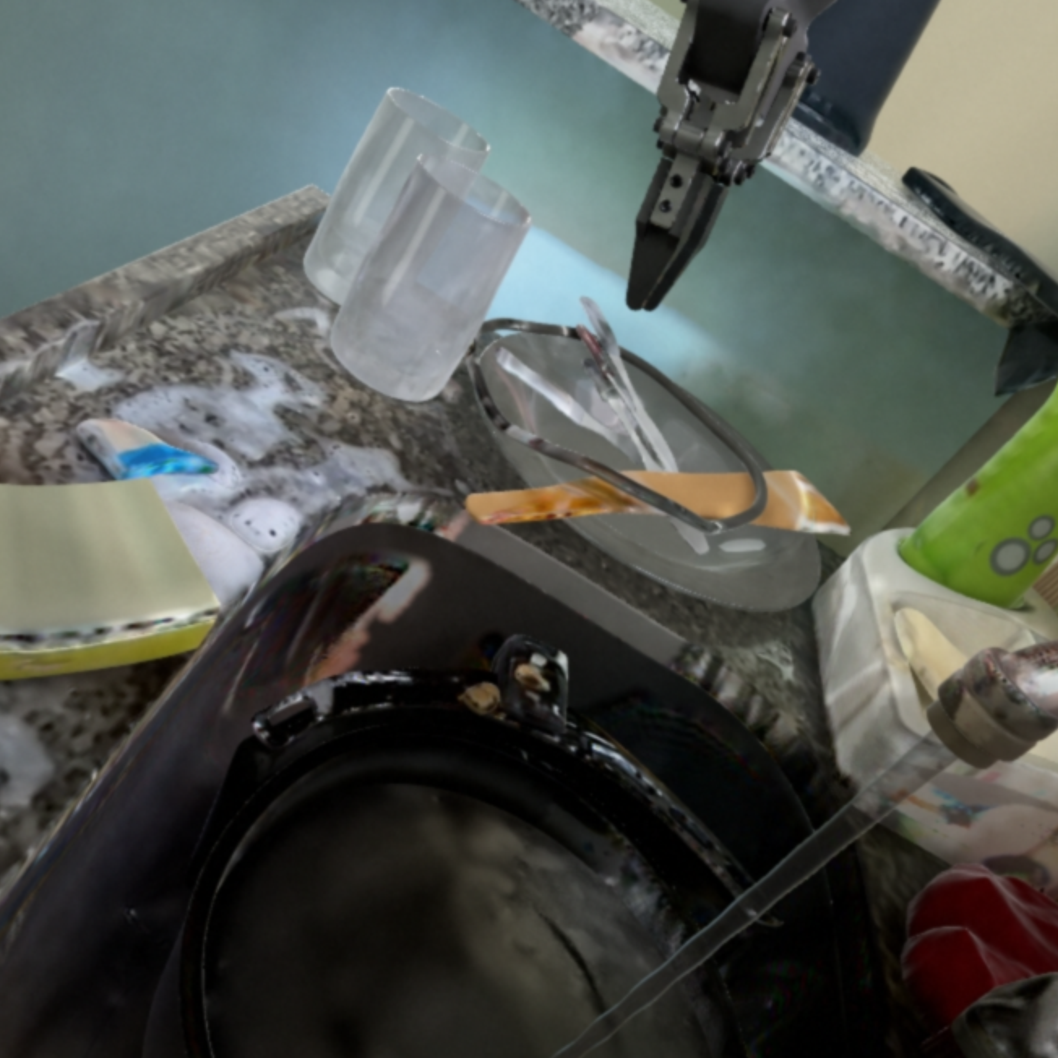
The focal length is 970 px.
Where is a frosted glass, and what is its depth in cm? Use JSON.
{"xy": [391, 294], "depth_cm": 49.3}
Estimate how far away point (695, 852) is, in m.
0.45
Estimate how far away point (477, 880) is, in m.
0.41
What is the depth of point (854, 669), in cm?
50.9
